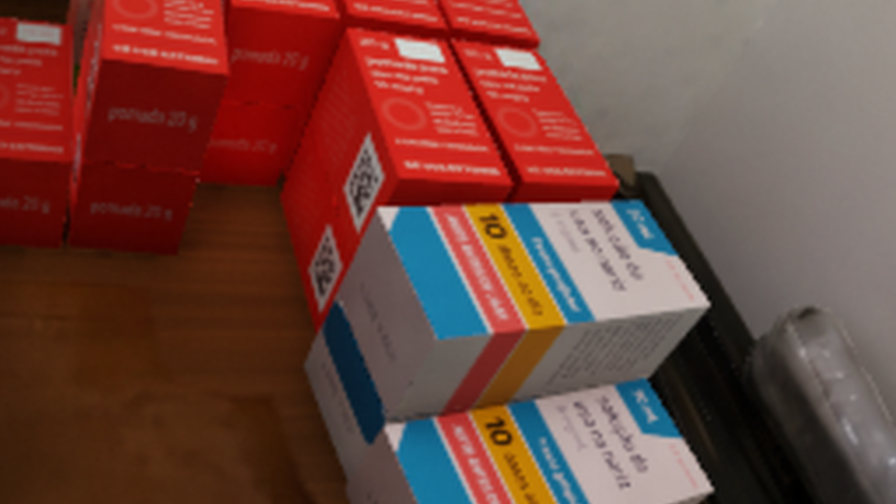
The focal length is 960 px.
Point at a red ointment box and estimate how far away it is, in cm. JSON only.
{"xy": [138, 96], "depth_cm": 28.9}
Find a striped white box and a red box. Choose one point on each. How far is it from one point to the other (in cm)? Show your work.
Striped white box: pixel (575, 278), depth ≈ 30.6 cm
Red box: pixel (15, 103), depth ≈ 30.3 cm
Difference across the image ≈ 20.2 cm
Depth difference = 30.6 - 30.3 = 0.3 cm
Total distance = √(difference across the image² + depth difference²) = √(20.2² + 0.3²) = 20.2 cm
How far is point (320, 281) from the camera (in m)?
0.35
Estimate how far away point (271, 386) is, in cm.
32.4
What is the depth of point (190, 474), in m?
0.28
